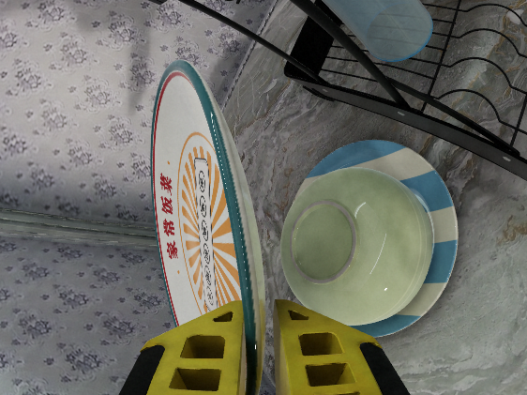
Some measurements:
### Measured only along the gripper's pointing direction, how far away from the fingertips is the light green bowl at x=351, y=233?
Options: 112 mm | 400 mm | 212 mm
112 mm

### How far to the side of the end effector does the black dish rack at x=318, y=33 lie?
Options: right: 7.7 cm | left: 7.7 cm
right: 7.7 cm

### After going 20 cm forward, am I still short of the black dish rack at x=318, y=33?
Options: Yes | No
Yes

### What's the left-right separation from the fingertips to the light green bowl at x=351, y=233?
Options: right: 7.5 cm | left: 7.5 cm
right: 7.5 cm

